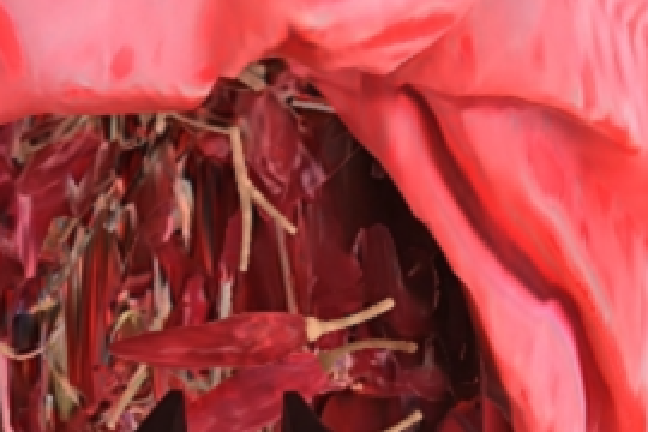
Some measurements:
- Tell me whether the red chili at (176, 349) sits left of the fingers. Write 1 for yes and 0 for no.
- 1
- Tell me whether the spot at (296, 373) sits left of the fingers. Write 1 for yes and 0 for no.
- 0
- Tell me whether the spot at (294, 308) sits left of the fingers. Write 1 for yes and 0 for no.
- 0
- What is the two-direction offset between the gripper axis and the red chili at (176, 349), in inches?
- 1.0 inches left, then 1.9 inches down
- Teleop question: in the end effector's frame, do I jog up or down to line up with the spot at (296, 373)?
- Down
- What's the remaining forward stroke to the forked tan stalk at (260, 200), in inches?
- Approx. 4.3 inches
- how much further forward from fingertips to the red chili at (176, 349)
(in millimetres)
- Approx. 84 millimetres
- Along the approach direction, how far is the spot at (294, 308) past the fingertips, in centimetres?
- Approx. 11.2 centimetres
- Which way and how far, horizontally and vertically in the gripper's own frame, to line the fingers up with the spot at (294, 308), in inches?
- 0.9 inches right, then 1.9 inches down
